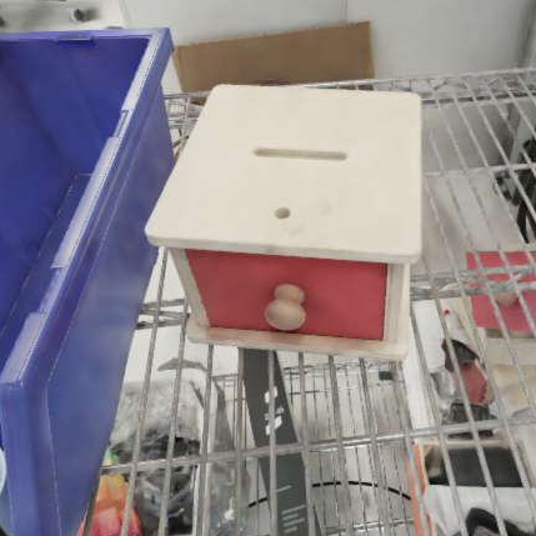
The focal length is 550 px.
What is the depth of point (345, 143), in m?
0.348
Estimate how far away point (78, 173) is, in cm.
49.3
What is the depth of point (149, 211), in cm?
39.4
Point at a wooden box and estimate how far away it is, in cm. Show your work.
Location: (289, 179)
Edge pixels: (151, 215), (420, 227)
Size in pixels = √((420 − 151)² + (227 − 215)²) = 269 px
Physical size ≈ 14.9 cm
Depth = focal length × physical size / size in pixels = 550 × 14.9 / 269 = 30.5 cm
